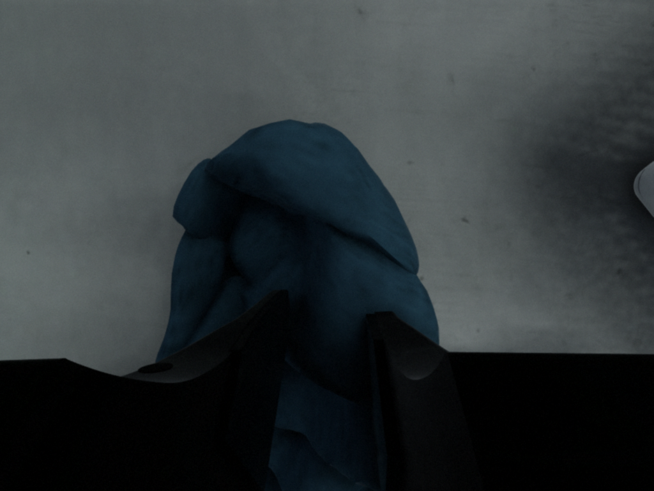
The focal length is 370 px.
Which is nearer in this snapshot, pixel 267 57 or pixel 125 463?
pixel 125 463

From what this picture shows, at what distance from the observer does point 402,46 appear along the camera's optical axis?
0.215 m

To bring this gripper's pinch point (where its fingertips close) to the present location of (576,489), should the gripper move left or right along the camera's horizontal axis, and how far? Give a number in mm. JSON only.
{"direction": "right", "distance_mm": 21}

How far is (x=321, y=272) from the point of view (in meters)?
0.132

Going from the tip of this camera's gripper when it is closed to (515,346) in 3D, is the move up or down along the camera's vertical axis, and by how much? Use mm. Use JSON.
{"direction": "down", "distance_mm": 46}

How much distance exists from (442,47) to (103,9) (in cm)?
20.4

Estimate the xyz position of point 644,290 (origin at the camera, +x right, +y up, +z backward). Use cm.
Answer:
(18.9, -2.7, -22.0)

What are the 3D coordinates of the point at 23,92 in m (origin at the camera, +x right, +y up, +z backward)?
(-0.189, 0.096, -0.232)

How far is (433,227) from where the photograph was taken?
0.736 feet

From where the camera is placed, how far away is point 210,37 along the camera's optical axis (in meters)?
0.222

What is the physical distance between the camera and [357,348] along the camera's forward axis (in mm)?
115

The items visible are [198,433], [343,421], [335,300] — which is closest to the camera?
[198,433]

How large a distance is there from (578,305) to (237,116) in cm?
23.6

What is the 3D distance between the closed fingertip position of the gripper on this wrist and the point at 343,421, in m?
0.052

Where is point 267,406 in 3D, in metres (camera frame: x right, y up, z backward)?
(-0.018, -0.050, -0.115)

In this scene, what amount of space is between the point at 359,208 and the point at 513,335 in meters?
0.165

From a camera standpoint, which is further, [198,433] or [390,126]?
[390,126]

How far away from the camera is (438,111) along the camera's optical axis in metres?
0.218

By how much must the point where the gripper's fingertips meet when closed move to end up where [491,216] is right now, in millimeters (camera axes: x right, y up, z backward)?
(101, 34, -78)

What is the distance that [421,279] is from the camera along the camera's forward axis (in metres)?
0.228

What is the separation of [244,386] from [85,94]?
230 millimetres

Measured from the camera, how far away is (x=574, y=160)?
8.49 inches

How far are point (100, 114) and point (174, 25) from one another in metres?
0.071

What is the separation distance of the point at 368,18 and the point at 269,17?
5.8 centimetres

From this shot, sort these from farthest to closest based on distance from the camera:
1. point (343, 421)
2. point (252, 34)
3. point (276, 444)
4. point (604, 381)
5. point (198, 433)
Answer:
point (252, 34) → point (276, 444) → point (343, 421) → point (198, 433) → point (604, 381)

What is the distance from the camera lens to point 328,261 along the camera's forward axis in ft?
0.412
